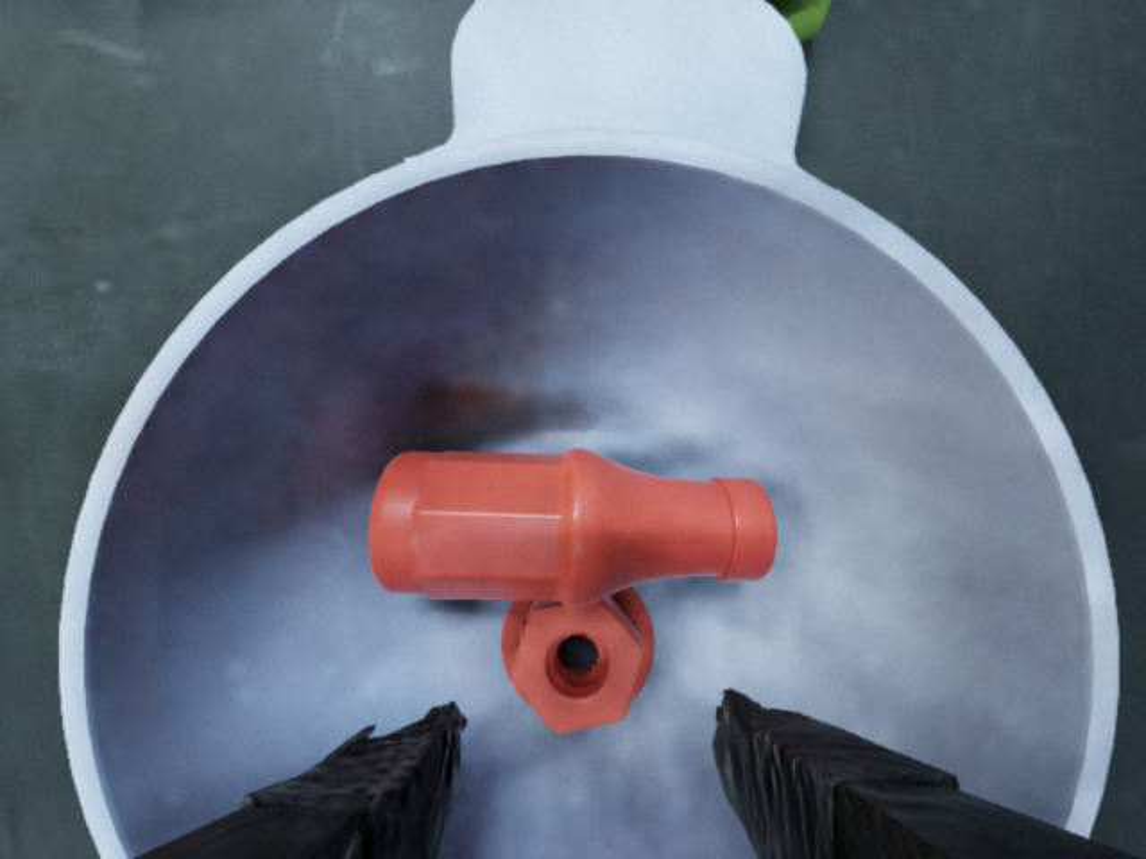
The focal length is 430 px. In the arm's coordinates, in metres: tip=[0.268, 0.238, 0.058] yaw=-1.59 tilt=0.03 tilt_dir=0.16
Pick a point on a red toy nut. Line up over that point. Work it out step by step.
Red toy nut: pixel (611, 700)
Where the gripper would land: (586, 630)
Error right in the image ≈ 0.005 m
Error up in the image ≈ -0.006 m
Image right, in the arm's axes = (cos(yaw), sin(yaw)) = (cos(-1.59), sin(-1.59)) = (-0.019, -1.000)
Image up, in the arm's axes = (-sin(yaw), cos(yaw)) = (1.000, -0.019)
Move = error right · image right + error up · image up = 0.005 · (-0.019, -1.000) + (-0.006) · (1.000, -0.019) = (-0.006, -0.005) m
Goal = tip + move = (0.268, 0.238) + (-0.006, -0.005) = (0.262, 0.233) m
Length of the move = √((-0.006)² + (-0.005)²) = 0.008 m
Lined up to begin with (within 0.02 m)? 0.008 < 0.02, so yes
